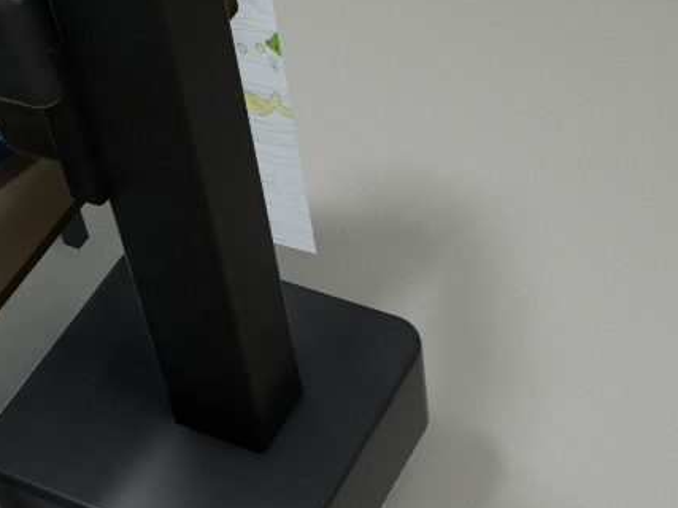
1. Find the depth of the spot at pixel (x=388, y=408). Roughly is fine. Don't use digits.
two hundred sixty-seven centimetres
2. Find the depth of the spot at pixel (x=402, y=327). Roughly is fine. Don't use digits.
two hundred seventy-seven centimetres
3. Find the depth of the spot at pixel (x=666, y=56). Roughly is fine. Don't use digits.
three hundred sixty-six centimetres
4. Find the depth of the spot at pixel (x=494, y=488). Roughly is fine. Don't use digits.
two hundred ninety-one centimetres
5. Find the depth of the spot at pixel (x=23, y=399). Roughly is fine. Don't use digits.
two hundred seventy-five centimetres
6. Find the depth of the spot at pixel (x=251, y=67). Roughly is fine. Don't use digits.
two hundred ninety-four centimetres
